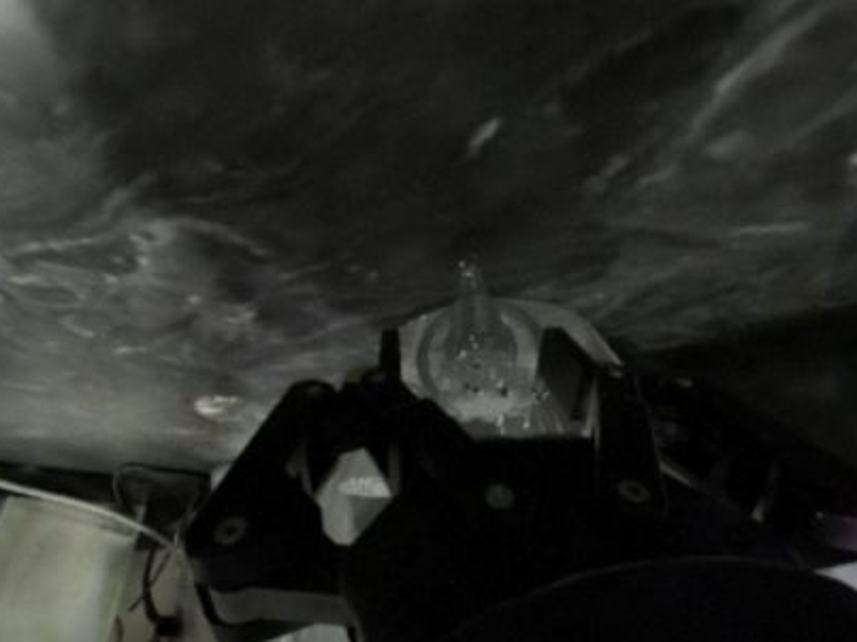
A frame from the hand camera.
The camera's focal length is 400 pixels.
### Robot, how far are your fingertips from the surface at column 476, row 124? Give it in metres.
about 0.084 m

### Please report the up or down distance, in the wrist camera image, between the gripper's pointing line and the surface at column 369, row 169. Give it in metres.
up by 0.069 m

### Ignoring left-right and up-down, how far ahead of the fingers along the gripper's pointing direction is the surface at column 369, row 169? Give it in metres.
about 0.018 m

### How far ahead of your fingertips is the surface at column 299, row 310, counting only the way the gripper faces? Give it in metres.
about 0.079 m

### How far sideways must you move the gripper to be aligned with the surface at column 299, row 310? Give it in metres.
left by 0.090 m

